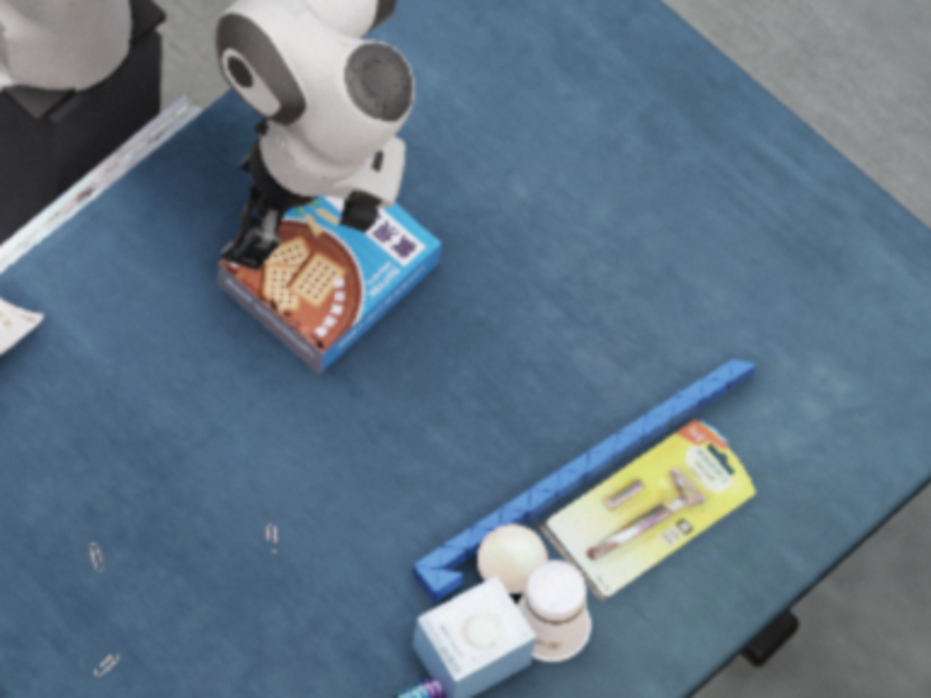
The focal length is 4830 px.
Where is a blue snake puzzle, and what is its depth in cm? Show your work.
Position in the image: (427, 568)
Endpoints: (419, 586), (753, 363)
Apparent span = sqrt((753 - 419)^2 + (586 - 363)^2) = 402 px
Actual span ≈ 39.0 cm
Distance = focal length * actual span / apparent span = 4830 * 39.0 / 402 = 468.6 cm
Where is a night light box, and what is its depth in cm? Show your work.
Position in the image: (476, 645)
Endpoints: (427, 668), (520, 614)
Apparent span = sqrt((520 - 427)^2 + (668 - 614)^2) = 108 px
Actual span ≈ 10.2 cm
Distance = focal length * actual span / apparent span = 4830 * 10.2 / 108 = 456.2 cm
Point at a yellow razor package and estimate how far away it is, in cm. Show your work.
Position in the image: (701, 490)
Endpoints: (623, 468), (678, 550)
Apparent span = sqrt((678 - 623)^2 + (550 - 468)^2) = 99 px
Actual span ≈ 9.5 cm
Distance = focal length * actual span / apparent span = 4830 * 9.5 / 99 = 463.5 cm
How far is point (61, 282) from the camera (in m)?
4.549
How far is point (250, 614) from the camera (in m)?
4.427
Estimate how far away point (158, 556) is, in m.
4.442
